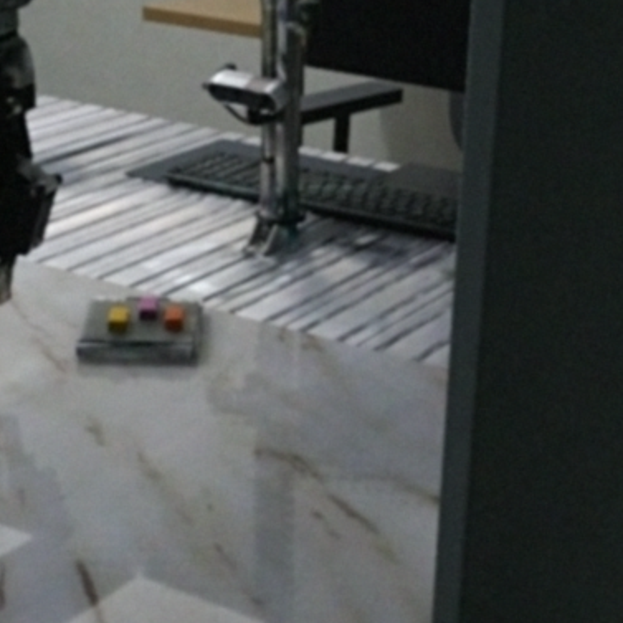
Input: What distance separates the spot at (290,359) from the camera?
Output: Approx. 1.37 metres
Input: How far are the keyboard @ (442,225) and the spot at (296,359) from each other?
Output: Approx. 0.37 metres
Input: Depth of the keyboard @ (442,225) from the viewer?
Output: Approx. 1.68 metres
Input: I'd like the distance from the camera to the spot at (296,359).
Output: Approx. 1.37 metres
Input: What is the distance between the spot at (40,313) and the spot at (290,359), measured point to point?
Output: Approx. 0.25 metres
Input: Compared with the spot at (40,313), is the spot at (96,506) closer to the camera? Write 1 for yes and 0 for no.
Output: 1
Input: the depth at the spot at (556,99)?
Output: Approx. 0.84 metres
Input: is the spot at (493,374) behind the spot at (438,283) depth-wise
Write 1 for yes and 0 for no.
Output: 0
